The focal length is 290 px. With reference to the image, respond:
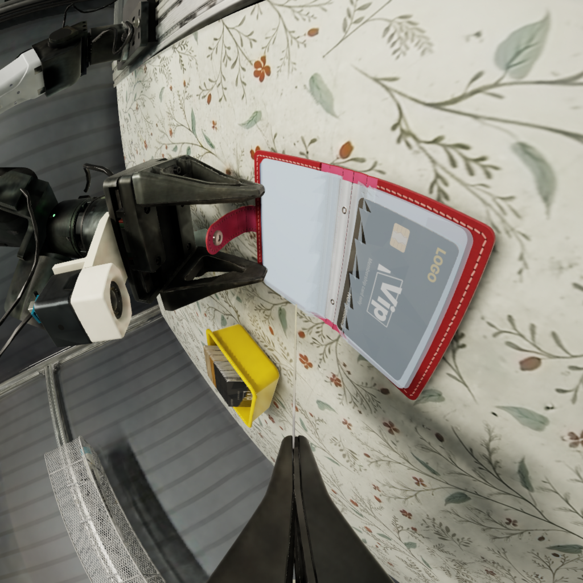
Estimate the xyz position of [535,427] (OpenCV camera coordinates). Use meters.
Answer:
(0.122, 0.068, 0.094)

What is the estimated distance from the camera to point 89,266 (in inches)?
4.92

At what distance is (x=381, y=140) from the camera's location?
0.113m

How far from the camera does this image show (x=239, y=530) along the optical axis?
44.7 cm

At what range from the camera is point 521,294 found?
0.291ft

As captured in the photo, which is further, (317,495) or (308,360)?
(308,360)

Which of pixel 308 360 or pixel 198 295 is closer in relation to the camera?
pixel 198 295

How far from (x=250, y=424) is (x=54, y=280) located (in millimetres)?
290

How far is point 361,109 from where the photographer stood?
0.112 metres

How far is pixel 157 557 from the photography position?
0.364 m

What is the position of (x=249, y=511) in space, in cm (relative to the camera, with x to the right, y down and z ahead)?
(-9.0, 47.3, 48.3)

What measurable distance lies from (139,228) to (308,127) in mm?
120

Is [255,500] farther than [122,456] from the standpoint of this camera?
No

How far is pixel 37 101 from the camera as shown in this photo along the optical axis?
0.364 m

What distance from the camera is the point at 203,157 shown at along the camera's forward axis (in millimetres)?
249

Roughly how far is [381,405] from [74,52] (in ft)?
1.728

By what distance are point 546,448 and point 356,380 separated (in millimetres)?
139
